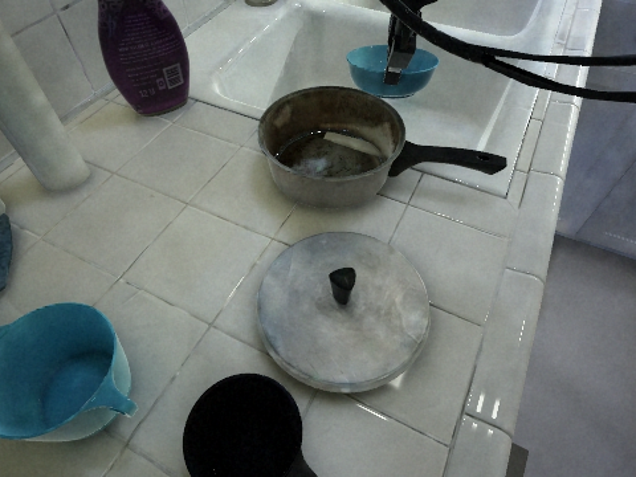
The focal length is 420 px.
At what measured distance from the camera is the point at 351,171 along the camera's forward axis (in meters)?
0.50

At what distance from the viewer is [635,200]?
1287 mm

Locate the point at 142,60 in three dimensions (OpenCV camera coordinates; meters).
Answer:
(-0.215, -0.218, 0.504)

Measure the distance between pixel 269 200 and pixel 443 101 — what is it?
0.54m

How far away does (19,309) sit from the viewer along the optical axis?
0.39m

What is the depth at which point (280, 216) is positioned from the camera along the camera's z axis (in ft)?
1.51

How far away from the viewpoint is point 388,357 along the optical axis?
0.34 metres

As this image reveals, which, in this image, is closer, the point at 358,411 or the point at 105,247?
the point at 358,411

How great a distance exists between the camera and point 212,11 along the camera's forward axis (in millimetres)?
756

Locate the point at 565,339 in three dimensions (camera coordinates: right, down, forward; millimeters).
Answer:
(791, 324, 1348)

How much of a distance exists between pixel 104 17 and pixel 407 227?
413 millimetres

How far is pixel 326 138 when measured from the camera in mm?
538

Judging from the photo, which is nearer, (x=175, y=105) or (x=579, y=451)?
(x=175, y=105)

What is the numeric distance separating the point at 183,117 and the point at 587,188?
4.190ft

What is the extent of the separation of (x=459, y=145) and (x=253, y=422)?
693mm

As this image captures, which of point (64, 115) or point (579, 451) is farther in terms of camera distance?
point (579, 451)

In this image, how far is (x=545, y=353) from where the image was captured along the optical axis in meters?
1.32
